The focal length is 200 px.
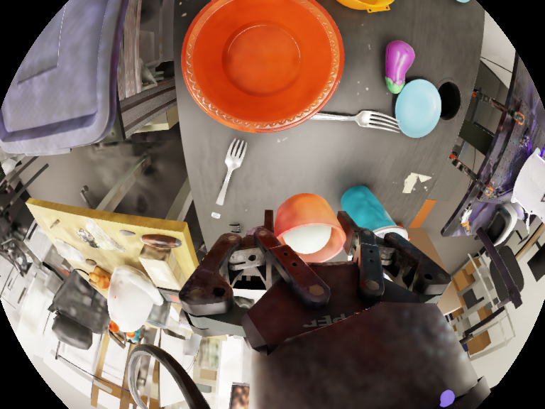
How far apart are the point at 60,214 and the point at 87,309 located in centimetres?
99.5

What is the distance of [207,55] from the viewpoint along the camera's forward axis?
17.7 cm

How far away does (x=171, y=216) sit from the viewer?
2.546 feet

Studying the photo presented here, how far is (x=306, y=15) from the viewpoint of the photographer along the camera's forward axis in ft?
0.449

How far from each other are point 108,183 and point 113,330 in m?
1.325

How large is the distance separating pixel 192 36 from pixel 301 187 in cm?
27.7

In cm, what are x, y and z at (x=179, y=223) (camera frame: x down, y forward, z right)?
(4.1, 39.7, -20.0)

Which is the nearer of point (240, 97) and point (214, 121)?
point (240, 97)

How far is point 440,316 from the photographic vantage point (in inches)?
1.40

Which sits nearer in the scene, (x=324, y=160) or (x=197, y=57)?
(x=197, y=57)

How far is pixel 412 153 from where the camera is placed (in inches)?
11.24

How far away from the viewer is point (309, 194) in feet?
0.515

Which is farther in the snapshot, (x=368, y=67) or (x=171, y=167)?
(x=171, y=167)

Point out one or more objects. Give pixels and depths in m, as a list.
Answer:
- bar clamp (455, 163): 0.357 m
- light blue plate (409, 106): 0.230 m
- red bowl (225, 75): 0.209 m

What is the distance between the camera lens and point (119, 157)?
3.506ft

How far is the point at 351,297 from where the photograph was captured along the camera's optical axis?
7.5cm

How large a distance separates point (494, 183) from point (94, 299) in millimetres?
2037

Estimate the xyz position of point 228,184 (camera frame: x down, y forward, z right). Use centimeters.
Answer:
(-3.3, 33.4, -7.5)
